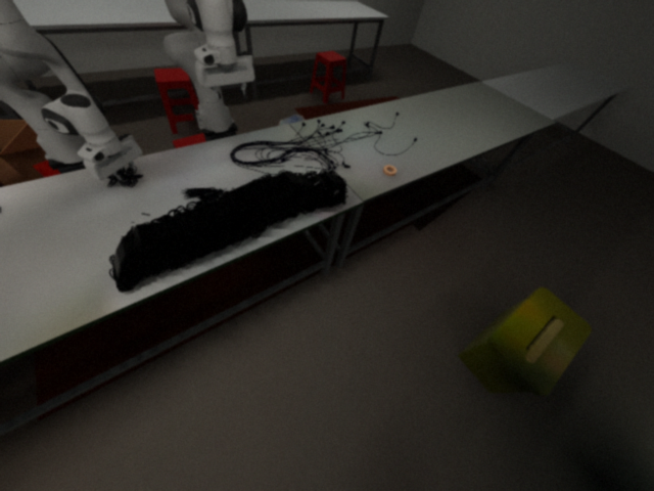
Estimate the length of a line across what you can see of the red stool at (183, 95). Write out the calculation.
Physical size ≈ 30.2 cm
Edges: (162, 102), (195, 92)
Apparent size = √((195 − 162)² + (102 − 92)²) = 34 px
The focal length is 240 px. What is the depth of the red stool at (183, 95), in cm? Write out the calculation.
Depth = focal length × physical size ÷ apparent size = 240 × 30.2 ÷ 34 = 213.2 cm
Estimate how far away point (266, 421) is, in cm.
120.5
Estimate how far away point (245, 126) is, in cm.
264.0
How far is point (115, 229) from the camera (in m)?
0.880
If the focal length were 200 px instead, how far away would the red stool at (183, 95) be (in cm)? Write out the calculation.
Depth = focal length × physical size ÷ apparent size = 200 × 30.2 ÷ 34 = 177.6 cm
